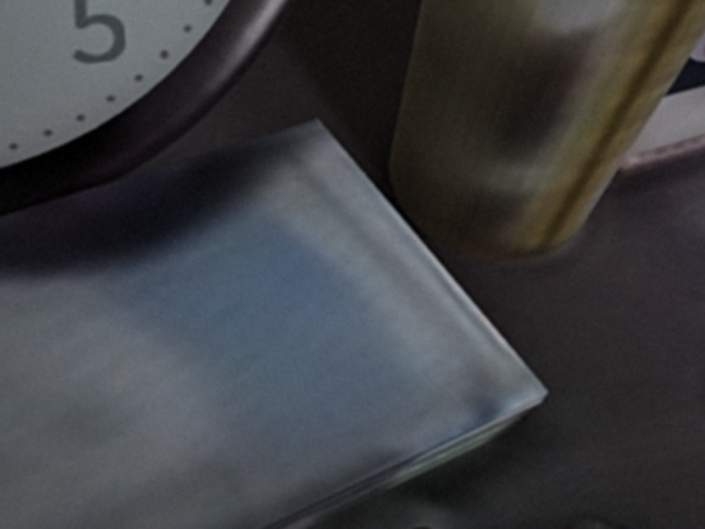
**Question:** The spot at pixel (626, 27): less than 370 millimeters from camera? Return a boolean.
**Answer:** True

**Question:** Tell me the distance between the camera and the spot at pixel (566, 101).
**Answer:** 317 millimeters

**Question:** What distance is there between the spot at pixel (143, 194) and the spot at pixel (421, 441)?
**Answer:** 125 millimeters

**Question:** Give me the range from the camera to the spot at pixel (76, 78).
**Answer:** 346 millimeters

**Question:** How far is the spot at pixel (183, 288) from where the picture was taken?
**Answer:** 332 millimeters

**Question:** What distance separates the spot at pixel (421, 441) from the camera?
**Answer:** 314 millimeters

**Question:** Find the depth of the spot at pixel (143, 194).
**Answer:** 351 millimeters

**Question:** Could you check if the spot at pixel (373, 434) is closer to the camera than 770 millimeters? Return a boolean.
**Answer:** True

